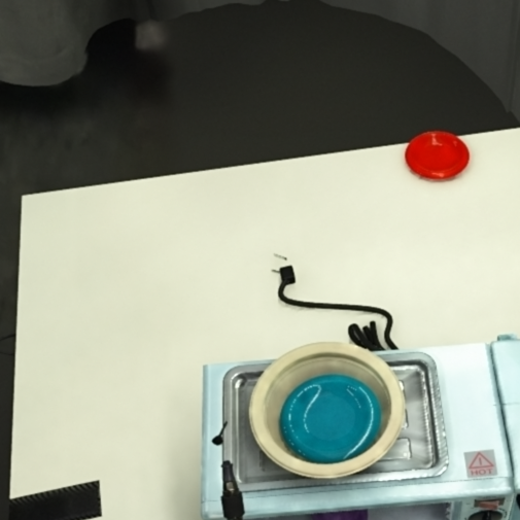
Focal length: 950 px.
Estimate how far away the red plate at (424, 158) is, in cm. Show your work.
Real span ≈ 9.9 cm
Opposite edges: (404, 155), (469, 155)
Span in pixels = 469 − 404 = 65 px
Depth = focal length × real span / span in pixels = 950 × 9.9 / 65 = 144.7 cm
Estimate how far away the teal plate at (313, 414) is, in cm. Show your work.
Real span ≈ 10.4 cm
Opposite edges: (280, 418), (380, 418)
Span in pixels = 380 − 280 = 100 px
Depth = focal length × real span / span in pixels = 950 × 10.4 / 100 = 98.8 cm
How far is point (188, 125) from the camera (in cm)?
261.2
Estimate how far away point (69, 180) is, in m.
2.509
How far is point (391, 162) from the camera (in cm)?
146.8
